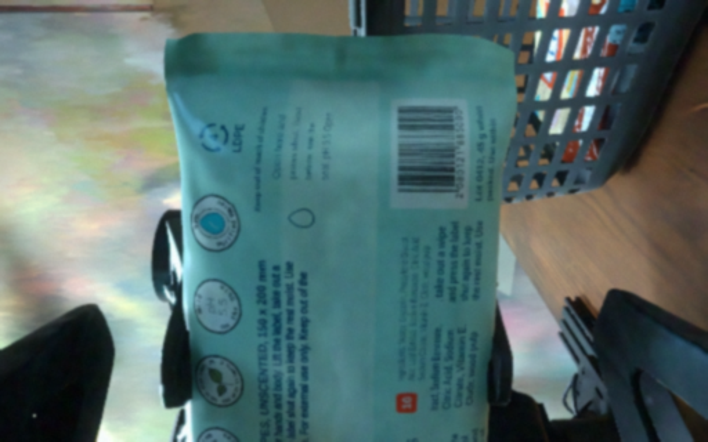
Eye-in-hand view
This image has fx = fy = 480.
Q1. please estimate depth for the light teal tissue pack at (309,141)
A1. Depth: 4.1 in.

Q2. Give me the depth of the grey plastic basket at (672,25).
A2. 14.6 in.

Q3. Tell me how far into the scene the point at (256,241) sits, measured from the camera.
A3. Somewhere near 4.2 in.

Q4. Checking: how far is the point at (474,25) from my camera right now?
A4. Looks like 13.8 in.

Q5. How far is the point at (227,383) from me, looking through this camera?
A5. Approximately 4.4 in.

Q6. Work out whether the point at (340,279) or the point at (163,236) is the more distant one.
A6. The point at (163,236) is further.

